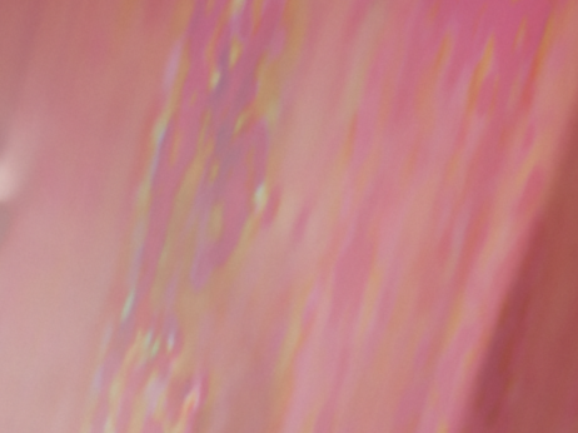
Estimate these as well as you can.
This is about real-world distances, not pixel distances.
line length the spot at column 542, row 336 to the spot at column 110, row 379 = 5.3 cm.
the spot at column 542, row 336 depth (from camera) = 18.4 cm.
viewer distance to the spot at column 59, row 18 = 18.2 cm.
